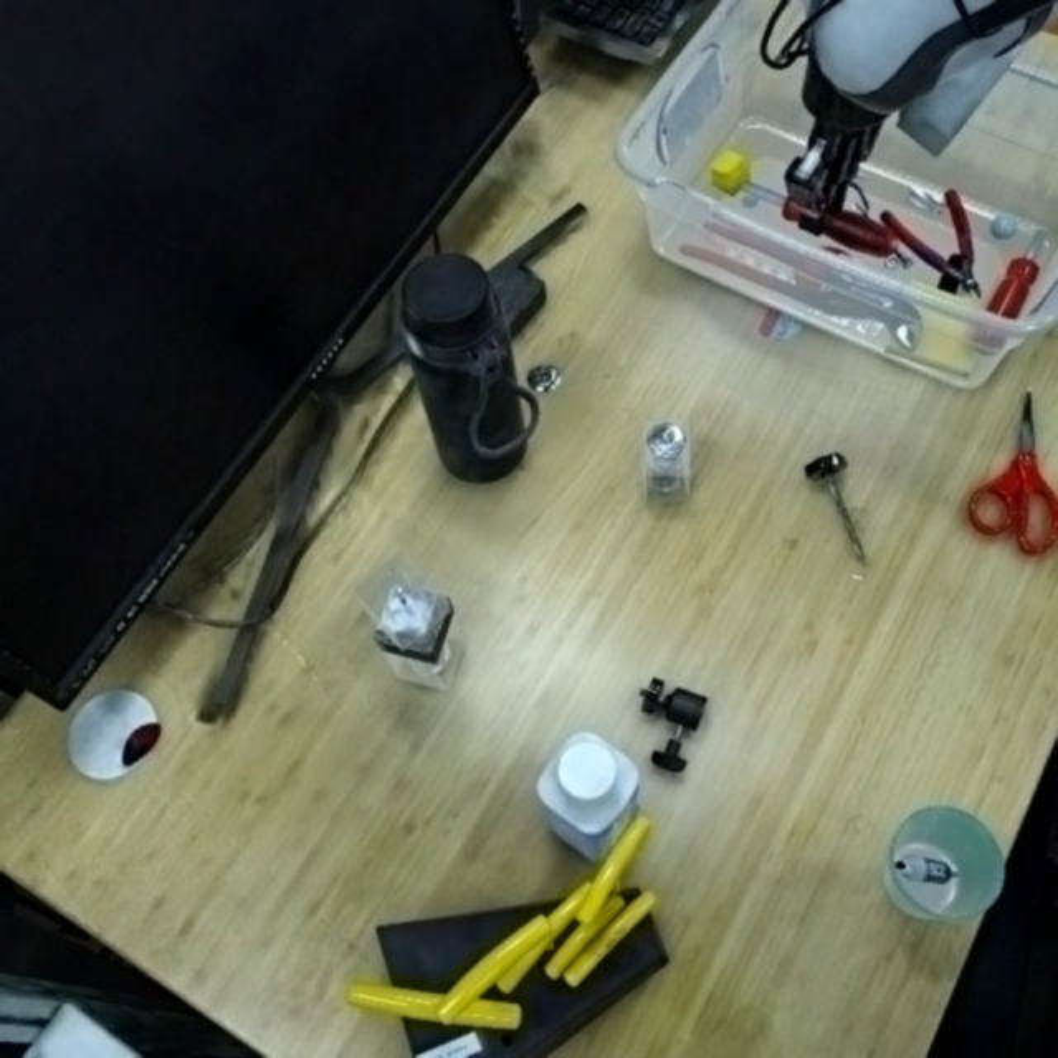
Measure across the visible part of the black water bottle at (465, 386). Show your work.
Real span ≈ 7.9 cm
Endpoints: (421, 400), (515, 371)
Span in pixels = √((515 − 421)² + (400 − 371)²) = 98 px
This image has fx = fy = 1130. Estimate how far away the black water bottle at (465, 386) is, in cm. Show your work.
Distance from the camera = focal length × real span ÷ span in pixels = 1130 × 7.9 ÷ 98 = 91.1 cm
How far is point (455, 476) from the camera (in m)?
1.01
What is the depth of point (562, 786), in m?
0.74
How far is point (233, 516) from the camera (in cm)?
101.9
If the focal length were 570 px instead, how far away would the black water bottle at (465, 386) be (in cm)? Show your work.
Distance from the camera = focal length × real span ÷ span in pixels = 570 × 7.9 ÷ 98 = 45.9 cm
